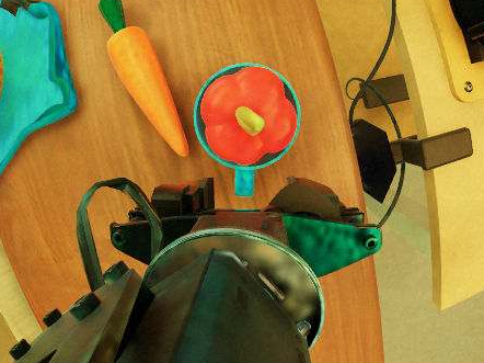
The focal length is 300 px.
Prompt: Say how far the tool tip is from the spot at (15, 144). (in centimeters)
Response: 19.9 cm.

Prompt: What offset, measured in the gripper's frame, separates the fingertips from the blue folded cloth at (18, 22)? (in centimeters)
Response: 18.5 cm left, then 12.8 cm up, then 1.4 cm forward.

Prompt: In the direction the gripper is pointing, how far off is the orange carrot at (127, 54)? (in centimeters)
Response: 1.0 cm.

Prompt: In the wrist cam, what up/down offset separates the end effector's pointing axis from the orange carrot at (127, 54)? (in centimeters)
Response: 8.5 cm up.

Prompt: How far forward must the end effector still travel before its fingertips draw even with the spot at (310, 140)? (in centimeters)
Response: 3.7 cm.

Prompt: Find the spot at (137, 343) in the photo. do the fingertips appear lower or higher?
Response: Higher.

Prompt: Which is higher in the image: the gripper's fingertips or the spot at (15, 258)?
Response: The gripper's fingertips.

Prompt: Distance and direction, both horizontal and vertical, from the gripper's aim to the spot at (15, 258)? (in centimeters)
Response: 22.9 cm left, then 7.8 cm down.

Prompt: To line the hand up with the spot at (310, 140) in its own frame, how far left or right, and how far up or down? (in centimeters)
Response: 3.9 cm right, then 3.0 cm up.

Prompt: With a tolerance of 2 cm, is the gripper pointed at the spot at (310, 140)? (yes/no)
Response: No.

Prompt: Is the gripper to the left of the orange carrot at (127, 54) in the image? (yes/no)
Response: No.

